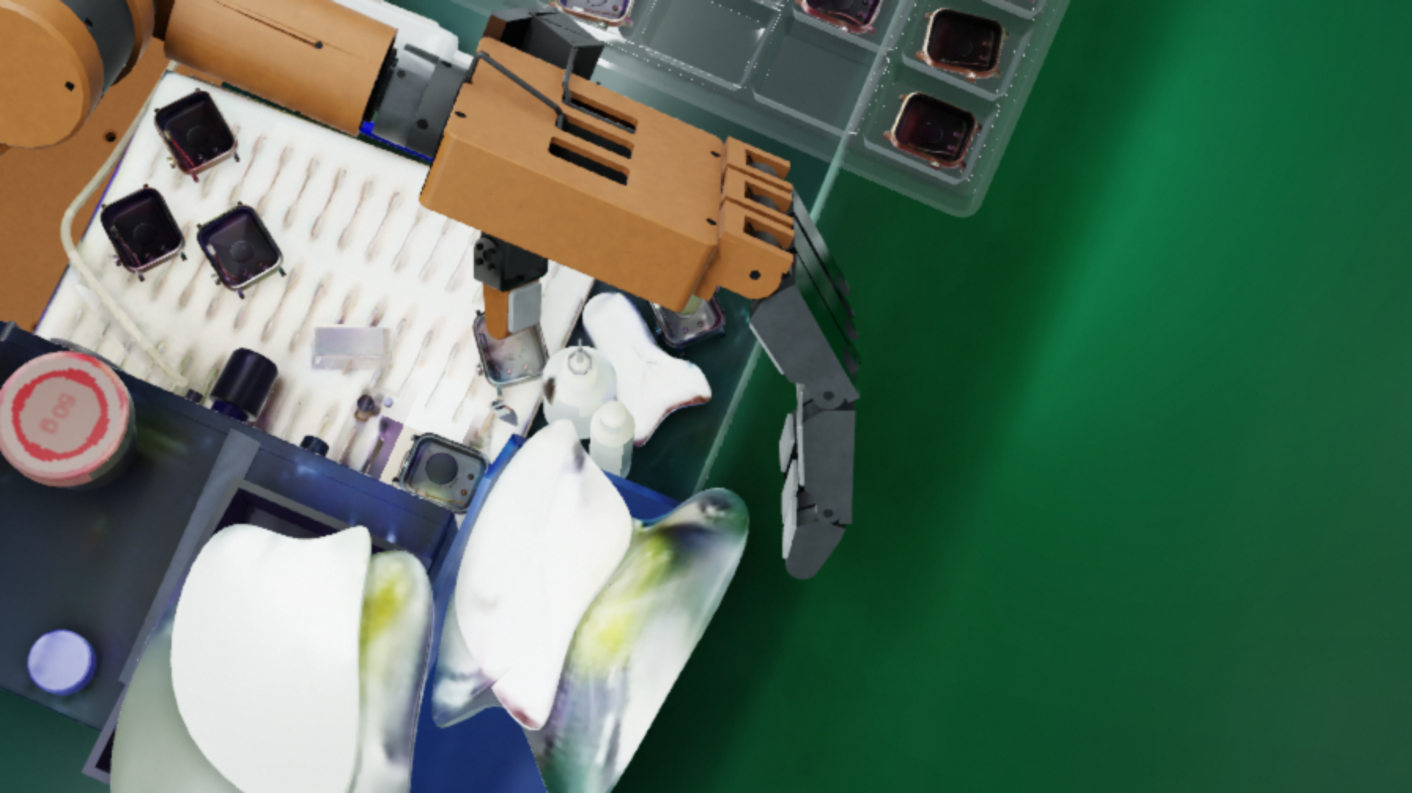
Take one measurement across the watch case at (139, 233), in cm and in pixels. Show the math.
Actual size ≈ 3.7 cm
Edges: (113, 247), (174, 217)
Apparent size = √((174 - 113)² + (247 - 217)²) = 68 px
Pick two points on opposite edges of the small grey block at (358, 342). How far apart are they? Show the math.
Actual size ≈ 4.5 cm
Edges: (313, 340), (395, 344)
Apparent size = √((395 - 313)² + (344 - 340)²) = 82 px
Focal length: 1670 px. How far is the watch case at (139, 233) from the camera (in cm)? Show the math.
Depth = focal length × actual size / apparent size = 1670 × 3.7 / 68 = 90.9 cm
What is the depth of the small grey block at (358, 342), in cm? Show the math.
Depth = focal length × actual size / apparent size = 1670 × 4.5 / 82 = 91.6 cm
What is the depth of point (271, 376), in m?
0.889
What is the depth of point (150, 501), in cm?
83.4
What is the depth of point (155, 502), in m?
0.834
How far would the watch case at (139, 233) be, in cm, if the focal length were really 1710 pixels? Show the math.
Depth = focal length × actual size / apparent size = 1710 × 3.7 / 68 = 93.0 cm
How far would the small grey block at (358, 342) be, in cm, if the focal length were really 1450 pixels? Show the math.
Depth = focal length × actual size / apparent size = 1450 × 4.5 / 82 = 79.6 cm
